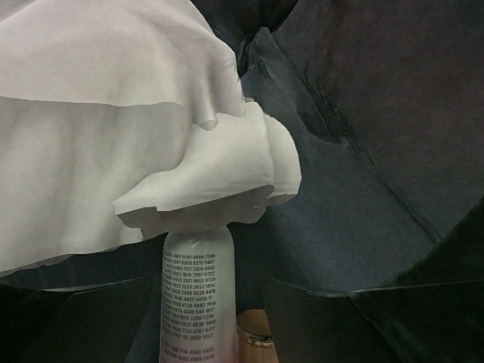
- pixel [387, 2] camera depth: 0.096 meters
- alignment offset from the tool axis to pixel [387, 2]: 0.097 meters right, then 0.146 meters up
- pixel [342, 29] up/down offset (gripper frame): 0.141 meters up
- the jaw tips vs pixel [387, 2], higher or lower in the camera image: lower
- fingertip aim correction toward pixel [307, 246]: 0.065 meters right, then 0.009 meters up
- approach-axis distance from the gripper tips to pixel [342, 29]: 0.055 meters
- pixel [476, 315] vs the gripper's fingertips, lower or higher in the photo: lower
